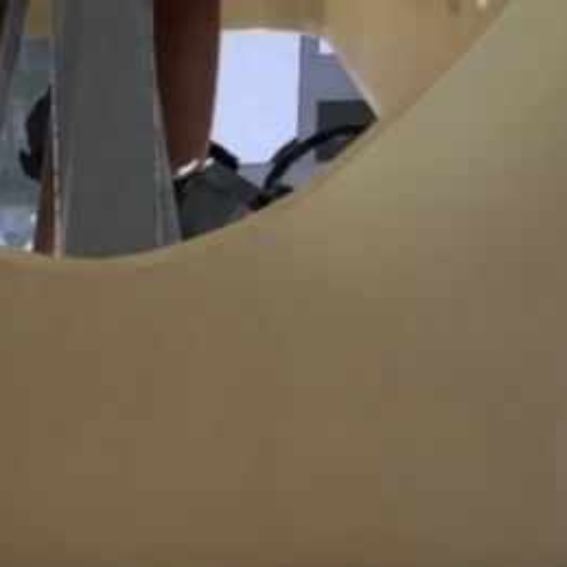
**Question:** Determine whether the point at <90, 443> or the point at <414, 33> is closer to the camera.
**Answer:** the point at <90, 443>

**Question:** Determine whether the point at <528, 388> or the point at <184, 27> is closer to the camera.
**Answer:** the point at <528, 388>

**Question:** Straight-line distance, the point at <414, 33> to the point at <90, 443>? Don't use digits.
**Answer:** three inches

**Question:** Measure how far the point at <252, 432> and the point at <184, 27> are from each other. Don't use digits.
**Answer:** four inches

